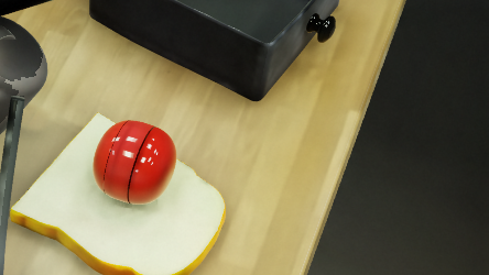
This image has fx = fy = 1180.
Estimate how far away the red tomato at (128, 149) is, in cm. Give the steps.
True size ≈ 5.7 cm
Edge pixels: (112, 197), (139, 121)
Apparent size = √((139 - 112)² + (197 - 121)²) = 81 px
Depth = focal length × true size / apparent size = 1180 × 5.7 / 81 = 83.0 cm
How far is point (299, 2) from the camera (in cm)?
98.2
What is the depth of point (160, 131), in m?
0.821
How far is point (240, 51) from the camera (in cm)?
89.2
